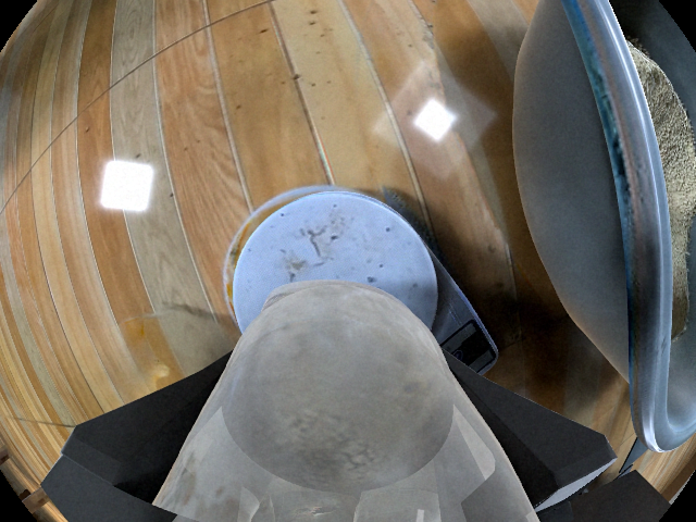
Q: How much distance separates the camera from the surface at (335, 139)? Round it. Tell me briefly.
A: The surface at (335, 139) has a depth from the camera of 20 cm.
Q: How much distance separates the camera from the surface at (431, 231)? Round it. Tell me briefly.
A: The surface at (431, 231) has a depth from the camera of 21 cm.
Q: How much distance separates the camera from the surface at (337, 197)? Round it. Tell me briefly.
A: The surface at (337, 197) has a depth from the camera of 17 cm.
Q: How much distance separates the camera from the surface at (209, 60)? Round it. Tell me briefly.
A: The surface at (209, 60) has a depth from the camera of 19 cm.
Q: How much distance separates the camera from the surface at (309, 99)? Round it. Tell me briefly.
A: The surface at (309, 99) has a depth from the camera of 20 cm.
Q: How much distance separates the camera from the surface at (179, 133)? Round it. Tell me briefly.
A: The surface at (179, 133) has a depth from the camera of 20 cm.
